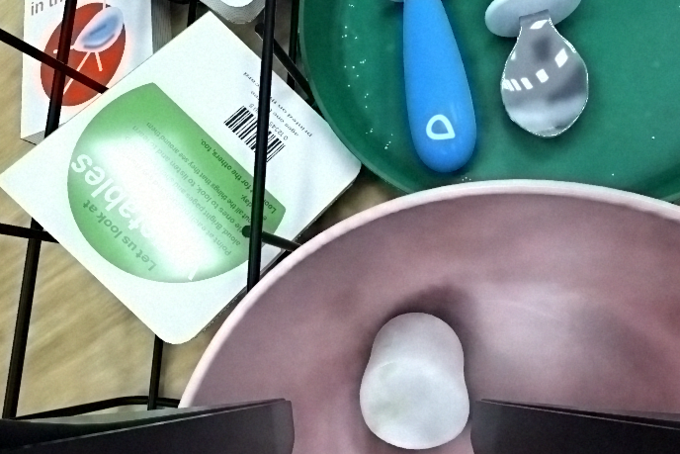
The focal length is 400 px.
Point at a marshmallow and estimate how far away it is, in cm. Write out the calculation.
Location: (414, 373)
Edge pixels: (414, 312), (414, 449)
Apparent size = 449 - 312 = 137 px
True size ≈ 4.1 cm
Depth = focal length * true size / apparent size = 400 * 4.1 / 137 = 12.0 cm
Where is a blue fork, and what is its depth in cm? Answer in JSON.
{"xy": [423, 53], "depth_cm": 14.8}
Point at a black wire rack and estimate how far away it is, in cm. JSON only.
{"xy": [264, 109], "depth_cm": 12.5}
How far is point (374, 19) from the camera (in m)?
0.176
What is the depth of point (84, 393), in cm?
19.6
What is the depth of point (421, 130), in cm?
14.6
